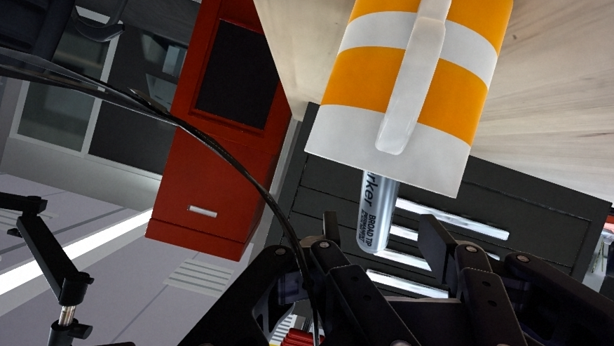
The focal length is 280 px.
Input: Give the depth of the grey pen at 377,193 relative to the camera. No need to be exact. Tell me briefly.
Output: The camera is separated from the grey pen at 377,193 by 0.15 m.
Input: Measured from the camera, is the point at 502,142 farther than the point at 147,107? Return a boolean.
Output: true
Input: How far back from the lens is the point at 532,294? No need to be exact. Tell me briefly.
Output: The distance from the camera to the point at 532,294 is 0.11 m.
Input: is the point at 298,94 nearer to camera compared to the point at 500,32
Return a boolean.
Output: false
Input: does the point at 292,88 sit further than 0.3 m away from the lens
Return a boolean.
Output: true
Input: What distance is the point at 530,210 from the camera at? No need to be exact. Tell me briefly.
Output: Along the camera's viewing axis, the point at 530,210 is 0.55 m out.
Input: The point at 530,210 is how far from the grey pen at 377,193? No need to be exact. Tell me briefly.
Output: The distance of the grey pen at 377,193 from the point at 530,210 is about 0.60 m.
